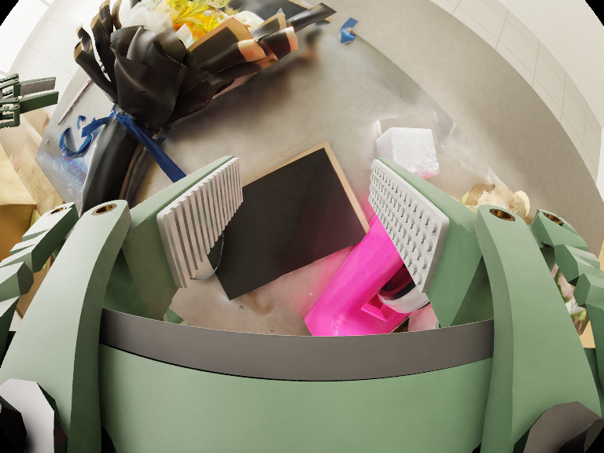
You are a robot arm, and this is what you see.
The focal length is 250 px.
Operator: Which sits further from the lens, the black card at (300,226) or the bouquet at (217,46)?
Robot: the black card
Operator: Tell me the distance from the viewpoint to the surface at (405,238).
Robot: I'd say 6.9 cm.
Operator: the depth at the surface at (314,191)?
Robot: I'd estimate 27.1 cm.
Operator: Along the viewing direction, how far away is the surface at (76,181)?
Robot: Maybe 28.1 cm.
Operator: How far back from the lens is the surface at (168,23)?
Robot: The camera is 16.7 cm from the surface at (168,23).
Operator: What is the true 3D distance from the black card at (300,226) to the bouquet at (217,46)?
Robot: It's about 19.8 cm.
